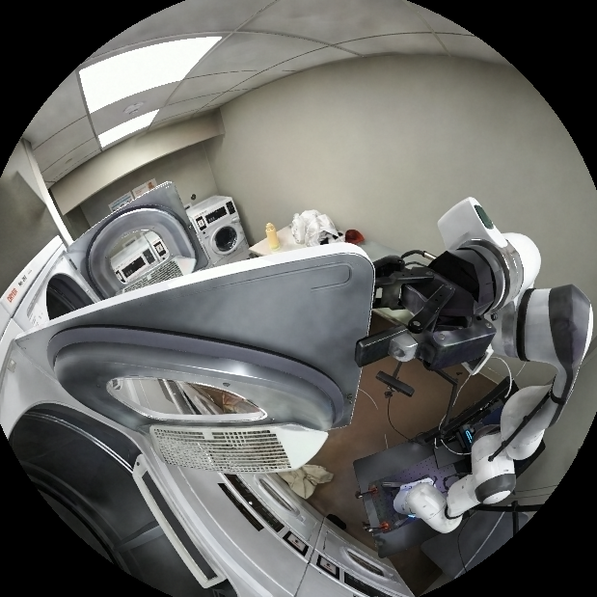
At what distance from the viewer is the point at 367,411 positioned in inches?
68.02

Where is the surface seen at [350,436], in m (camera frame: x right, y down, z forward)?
(0.447, 1.174, 1.594)

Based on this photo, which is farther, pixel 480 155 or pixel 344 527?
pixel 344 527

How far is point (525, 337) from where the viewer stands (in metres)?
0.165

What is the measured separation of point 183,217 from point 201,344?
89.8 cm

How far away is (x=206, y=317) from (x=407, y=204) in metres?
1.752

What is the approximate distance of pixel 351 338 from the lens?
0.615 ft

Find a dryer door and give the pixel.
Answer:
[257,342]

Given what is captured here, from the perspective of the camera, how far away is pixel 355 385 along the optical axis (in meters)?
0.270

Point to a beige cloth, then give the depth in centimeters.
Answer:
(315, 474), 131.8 centimeters

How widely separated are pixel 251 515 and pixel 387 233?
6.781ft

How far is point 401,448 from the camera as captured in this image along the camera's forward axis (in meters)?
0.861

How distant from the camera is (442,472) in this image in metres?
0.695

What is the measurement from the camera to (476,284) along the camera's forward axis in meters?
0.146

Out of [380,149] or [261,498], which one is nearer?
[261,498]

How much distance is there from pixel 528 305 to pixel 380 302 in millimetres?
210

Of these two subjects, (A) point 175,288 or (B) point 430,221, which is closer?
(A) point 175,288

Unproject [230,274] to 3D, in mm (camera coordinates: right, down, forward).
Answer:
(-41, -15, 128)

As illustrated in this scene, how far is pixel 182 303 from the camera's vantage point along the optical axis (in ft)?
0.454
